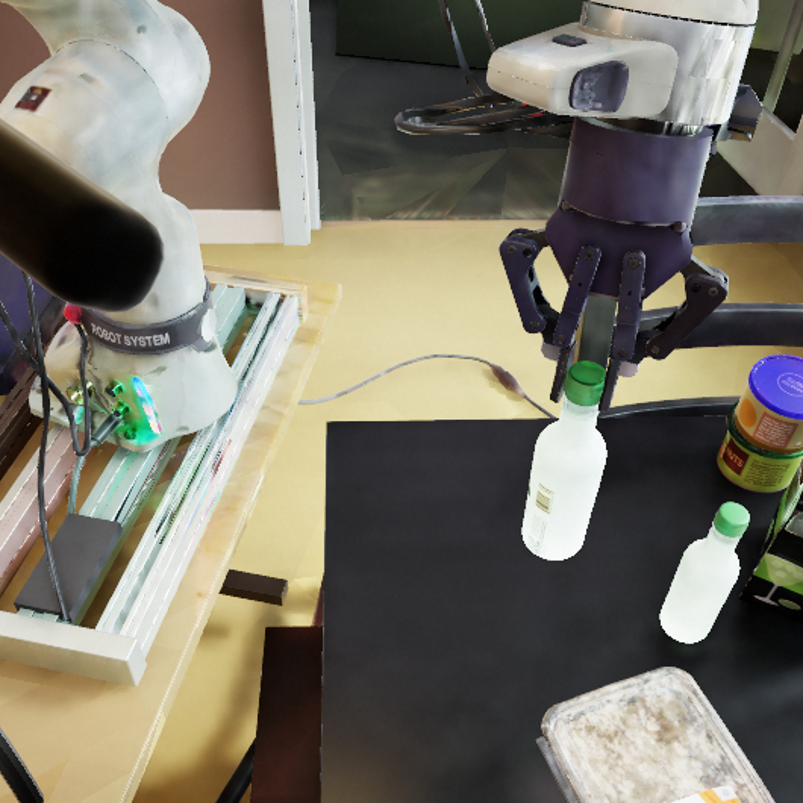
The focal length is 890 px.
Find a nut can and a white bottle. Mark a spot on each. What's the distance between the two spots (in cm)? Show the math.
Nut can: at (800, 388), depth ≈ 90.5 cm
White bottle: at (702, 588), depth ≈ 77.0 cm
Gap across the image ≈ 23.1 cm
Depth gap = 90.5 − 77.0 = 13.5 cm
Straight-line distance = √(gap across the image² + depth gap²) = √(23.1² + 13.5²) = 26.8 cm
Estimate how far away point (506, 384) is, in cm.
215.5
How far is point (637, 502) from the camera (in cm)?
95.6
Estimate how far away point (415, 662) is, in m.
0.810
